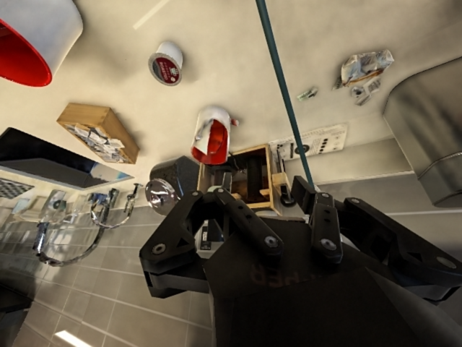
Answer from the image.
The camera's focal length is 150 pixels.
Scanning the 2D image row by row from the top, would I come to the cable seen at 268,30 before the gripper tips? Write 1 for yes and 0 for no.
1
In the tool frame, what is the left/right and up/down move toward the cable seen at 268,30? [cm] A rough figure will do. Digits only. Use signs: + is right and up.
(1, 15)
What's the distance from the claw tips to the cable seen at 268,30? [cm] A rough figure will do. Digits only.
17
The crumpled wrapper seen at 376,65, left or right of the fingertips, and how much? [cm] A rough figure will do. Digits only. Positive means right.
19
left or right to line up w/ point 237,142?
left
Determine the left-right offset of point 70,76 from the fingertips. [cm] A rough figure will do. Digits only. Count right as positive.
-35
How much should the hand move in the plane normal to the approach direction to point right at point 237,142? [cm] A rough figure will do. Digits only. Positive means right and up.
(-2, -2)
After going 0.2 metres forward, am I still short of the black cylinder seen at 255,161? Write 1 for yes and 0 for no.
1
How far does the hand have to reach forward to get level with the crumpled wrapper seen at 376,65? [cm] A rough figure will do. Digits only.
14
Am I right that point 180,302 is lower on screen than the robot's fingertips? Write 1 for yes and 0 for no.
1
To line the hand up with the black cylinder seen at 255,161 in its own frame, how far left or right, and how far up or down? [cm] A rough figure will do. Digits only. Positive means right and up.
(4, -9)
